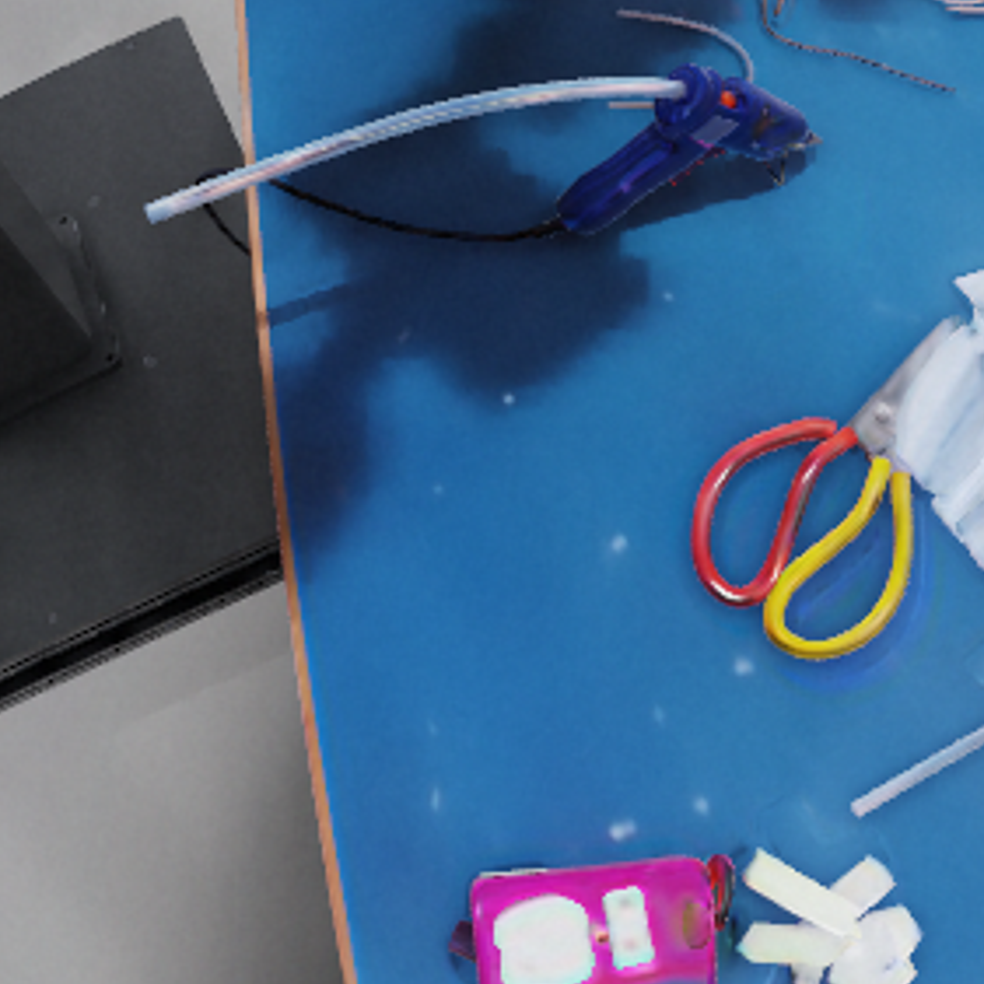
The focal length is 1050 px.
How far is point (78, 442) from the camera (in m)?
0.846
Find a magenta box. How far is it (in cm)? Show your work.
Position in the image: (646, 915)
Edges: (458, 952), (724, 927)
Size in pixels = √((724 − 458)² + (952 − 927)²) = 267 px
Actual size ≈ 11.1 cm
Distance from the camera = focal length × actual size ÷ size in pixels = 1050 × 11.1 ÷ 267 = 43.7 cm
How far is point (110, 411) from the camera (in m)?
0.852
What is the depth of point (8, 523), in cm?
83.2
